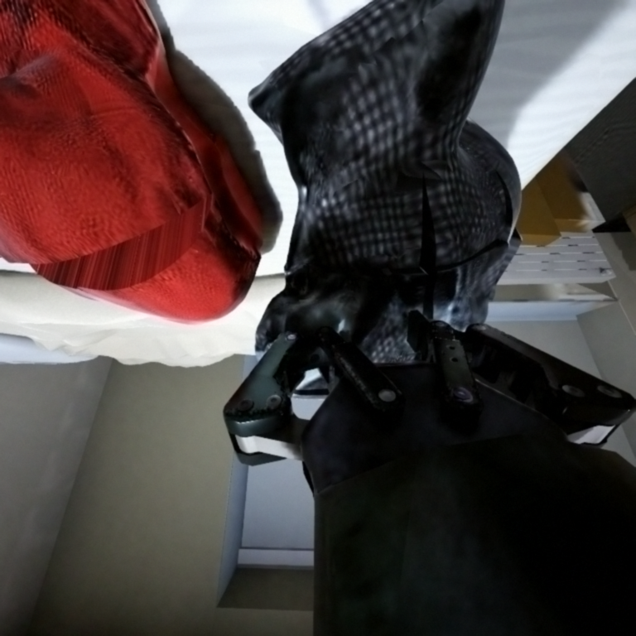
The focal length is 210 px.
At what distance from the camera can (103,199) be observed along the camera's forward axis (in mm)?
140

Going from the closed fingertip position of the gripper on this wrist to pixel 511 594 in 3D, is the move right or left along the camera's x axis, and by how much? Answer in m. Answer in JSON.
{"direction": "left", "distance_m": 0.016}

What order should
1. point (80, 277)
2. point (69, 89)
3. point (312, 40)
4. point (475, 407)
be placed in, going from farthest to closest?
point (80, 277)
point (69, 89)
point (312, 40)
point (475, 407)

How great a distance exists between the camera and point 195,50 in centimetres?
19.1

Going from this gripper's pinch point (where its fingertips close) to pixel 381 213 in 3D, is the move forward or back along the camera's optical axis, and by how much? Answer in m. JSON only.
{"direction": "back", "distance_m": 0.036}

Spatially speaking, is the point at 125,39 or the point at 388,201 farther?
the point at 125,39

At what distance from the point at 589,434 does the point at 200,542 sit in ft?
6.635

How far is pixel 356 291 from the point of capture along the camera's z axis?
0.451 feet

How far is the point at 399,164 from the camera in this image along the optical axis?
0.416 feet

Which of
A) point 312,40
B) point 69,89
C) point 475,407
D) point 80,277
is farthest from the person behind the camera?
point 80,277

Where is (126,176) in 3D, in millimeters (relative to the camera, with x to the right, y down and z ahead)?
(-126, -93, 142)

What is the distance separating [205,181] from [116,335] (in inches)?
44.21

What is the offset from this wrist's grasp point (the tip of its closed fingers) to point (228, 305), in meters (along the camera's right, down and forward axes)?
(-0.140, -0.008, 0.081)

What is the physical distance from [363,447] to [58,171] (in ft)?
0.750

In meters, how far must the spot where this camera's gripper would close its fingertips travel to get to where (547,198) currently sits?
1.715

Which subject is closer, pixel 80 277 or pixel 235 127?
pixel 80 277

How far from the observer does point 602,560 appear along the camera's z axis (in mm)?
24

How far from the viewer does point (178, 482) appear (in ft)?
4.736

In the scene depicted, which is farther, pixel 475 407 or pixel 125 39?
pixel 125 39

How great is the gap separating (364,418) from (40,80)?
28.8 centimetres

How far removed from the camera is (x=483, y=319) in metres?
0.185

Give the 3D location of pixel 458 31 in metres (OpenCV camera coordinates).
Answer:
(0.063, -0.128, 0.096)

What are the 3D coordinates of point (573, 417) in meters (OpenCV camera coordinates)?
(0.087, 0.034, 0.073)

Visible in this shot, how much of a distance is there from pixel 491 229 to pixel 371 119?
0.384 ft

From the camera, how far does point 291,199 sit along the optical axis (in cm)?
31.1

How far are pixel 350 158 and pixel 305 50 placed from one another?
0.056 m

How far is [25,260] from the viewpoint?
0.170 meters
